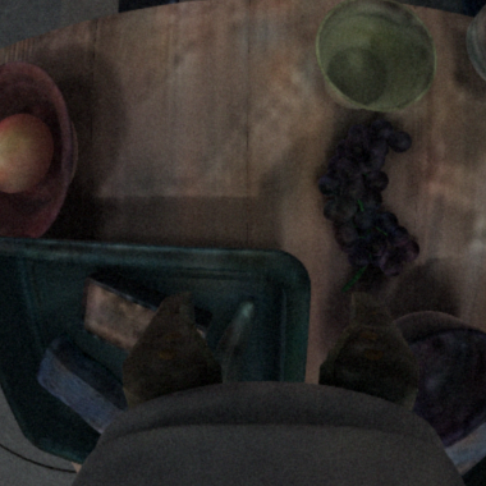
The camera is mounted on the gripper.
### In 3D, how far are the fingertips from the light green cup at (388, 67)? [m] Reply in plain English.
Around 0.204 m, I'd say.

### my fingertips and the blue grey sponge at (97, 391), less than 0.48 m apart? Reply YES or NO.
YES

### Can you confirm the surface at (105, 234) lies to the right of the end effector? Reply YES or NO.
NO

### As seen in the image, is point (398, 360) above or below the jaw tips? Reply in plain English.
Point (398, 360) appears below the jaw tips in the image.

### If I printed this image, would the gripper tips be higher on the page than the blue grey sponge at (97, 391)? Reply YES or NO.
YES.

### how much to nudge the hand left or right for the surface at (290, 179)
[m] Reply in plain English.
Should be 0.015 m to the right.

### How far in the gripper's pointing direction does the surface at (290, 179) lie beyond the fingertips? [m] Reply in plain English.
Estimated 0.112 m.

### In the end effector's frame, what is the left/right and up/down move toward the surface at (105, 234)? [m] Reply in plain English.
You'd move 0.164 m to the left and 0.013 m up.

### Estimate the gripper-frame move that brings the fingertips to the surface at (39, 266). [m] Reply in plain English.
The TCP reaches the surface at (39, 266) after a tool-frame translation of 0.258 m to the left, 0.023 m down and 0.120 m forward.

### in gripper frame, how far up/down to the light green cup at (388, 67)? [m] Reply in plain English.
Shift 0.159 m up.

